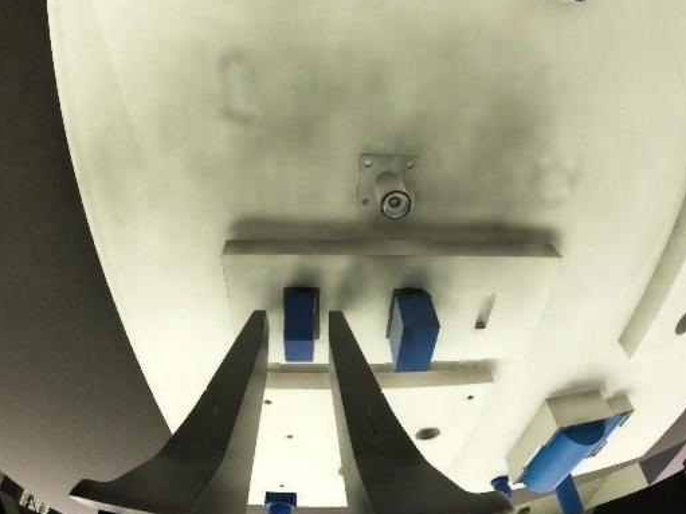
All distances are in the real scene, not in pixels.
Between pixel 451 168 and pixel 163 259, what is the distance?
0.100 metres

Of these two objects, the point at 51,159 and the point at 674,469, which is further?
the point at 674,469

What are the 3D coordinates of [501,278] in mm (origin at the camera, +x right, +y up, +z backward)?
(54, -7, -129)

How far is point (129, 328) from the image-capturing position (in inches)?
5.74

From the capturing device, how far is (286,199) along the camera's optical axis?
0.390 ft

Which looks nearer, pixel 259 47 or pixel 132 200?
pixel 259 47

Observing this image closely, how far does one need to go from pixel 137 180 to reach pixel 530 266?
0.133 m

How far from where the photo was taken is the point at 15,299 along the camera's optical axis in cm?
14.3

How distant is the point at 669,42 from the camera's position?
0.090 metres

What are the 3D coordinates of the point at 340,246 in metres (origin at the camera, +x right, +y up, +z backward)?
(-0.001, 0.003, -0.125)

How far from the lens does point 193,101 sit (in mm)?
100

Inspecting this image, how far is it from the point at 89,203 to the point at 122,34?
58 mm

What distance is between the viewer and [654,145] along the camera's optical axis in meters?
0.111

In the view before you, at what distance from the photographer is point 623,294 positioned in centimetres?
14.9

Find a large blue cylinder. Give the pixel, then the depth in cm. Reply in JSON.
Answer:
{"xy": [544, 462], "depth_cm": 18.4}

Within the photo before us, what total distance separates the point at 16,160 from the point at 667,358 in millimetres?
343

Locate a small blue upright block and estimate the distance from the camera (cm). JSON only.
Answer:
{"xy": [301, 326], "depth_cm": 11.9}

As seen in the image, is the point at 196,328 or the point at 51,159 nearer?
the point at 51,159

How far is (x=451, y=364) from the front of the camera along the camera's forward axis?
0.165 meters
